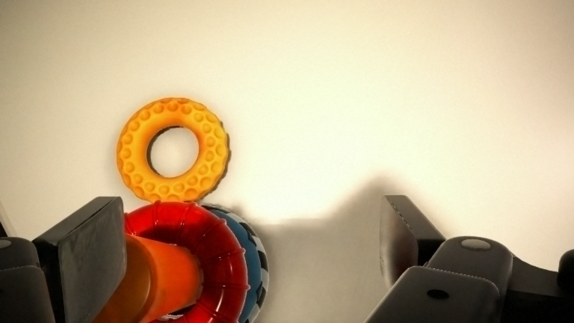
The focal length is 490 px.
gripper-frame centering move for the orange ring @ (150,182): Left: 3.7 in / down: 1.6 in.
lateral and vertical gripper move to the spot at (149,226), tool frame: Left: 2.7 in / down: 1.8 in.
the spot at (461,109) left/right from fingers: Right: 6.0 in.
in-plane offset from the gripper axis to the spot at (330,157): Right: 1.7 in / down: 1.1 in.
